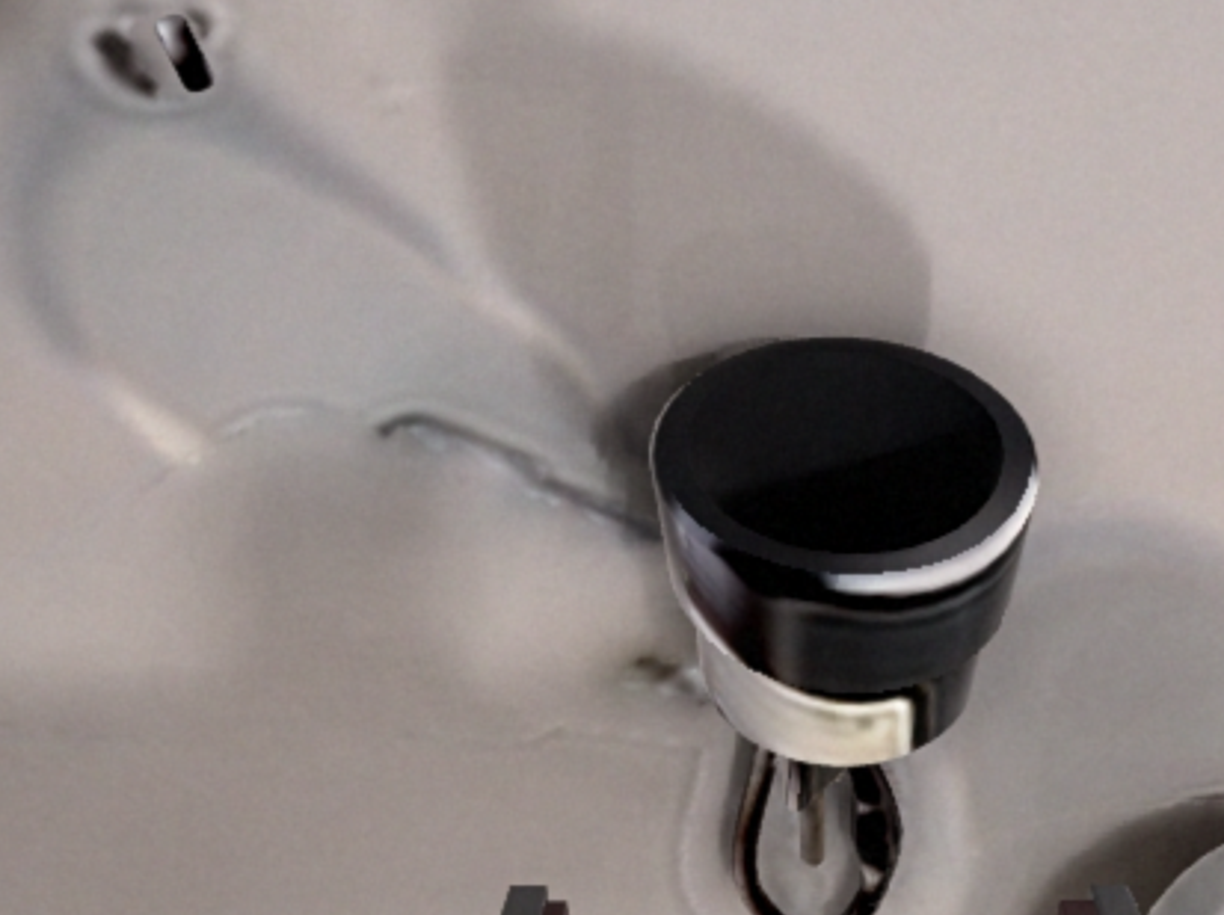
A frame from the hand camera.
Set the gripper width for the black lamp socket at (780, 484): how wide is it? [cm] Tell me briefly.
The real width of the black lamp socket at (780, 484) is roughly 3.9 centimetres.
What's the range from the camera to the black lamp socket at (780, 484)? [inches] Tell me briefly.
From the lens, the black lamp socket at (780, 484) is about 6.8 inches away.
